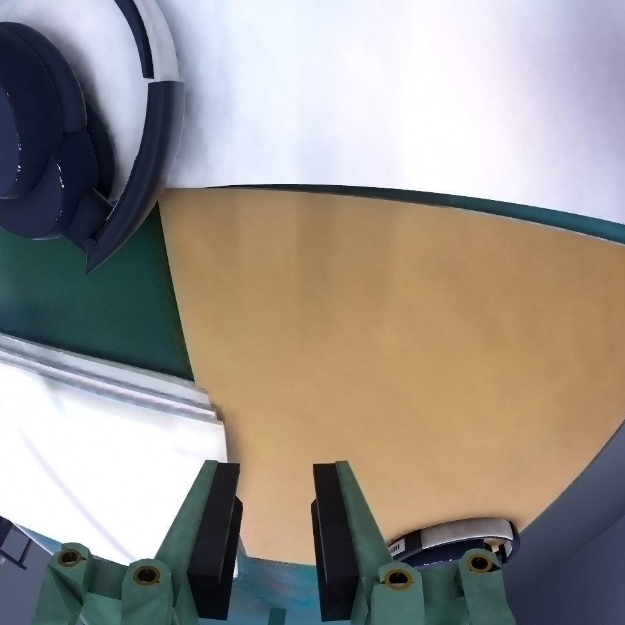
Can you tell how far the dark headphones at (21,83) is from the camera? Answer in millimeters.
About 85 mm.

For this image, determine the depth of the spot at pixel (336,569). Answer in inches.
Depth: 2.8 in.

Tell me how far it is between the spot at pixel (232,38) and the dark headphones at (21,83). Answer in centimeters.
I get 8.6 cm.

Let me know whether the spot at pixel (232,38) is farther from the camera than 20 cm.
no

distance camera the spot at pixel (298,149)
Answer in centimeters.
14.3 cm, roughly.

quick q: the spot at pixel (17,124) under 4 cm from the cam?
no

